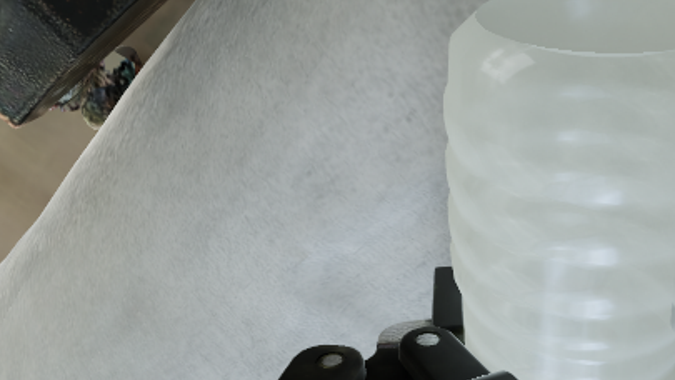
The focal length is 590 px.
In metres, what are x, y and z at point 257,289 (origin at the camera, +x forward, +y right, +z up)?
(0.215, -0.026, -0.035)

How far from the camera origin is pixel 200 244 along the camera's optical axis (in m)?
0.223

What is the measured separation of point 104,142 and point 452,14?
17.2cm

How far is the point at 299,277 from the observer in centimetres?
20.7

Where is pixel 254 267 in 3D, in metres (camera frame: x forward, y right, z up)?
(0.213, -0.027, -0.027)

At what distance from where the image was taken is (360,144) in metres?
0.184

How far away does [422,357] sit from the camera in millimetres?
109

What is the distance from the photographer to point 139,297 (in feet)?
0.800

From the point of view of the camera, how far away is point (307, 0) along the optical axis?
192 millimetres

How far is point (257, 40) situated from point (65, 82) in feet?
1.450

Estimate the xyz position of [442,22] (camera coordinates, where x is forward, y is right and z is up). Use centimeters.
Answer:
(16.5, 3.0, 4.7)

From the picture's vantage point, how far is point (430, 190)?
7.28 inches

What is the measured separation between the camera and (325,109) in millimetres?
187

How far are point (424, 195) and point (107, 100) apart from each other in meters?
0.548

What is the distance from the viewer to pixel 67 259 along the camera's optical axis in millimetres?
275
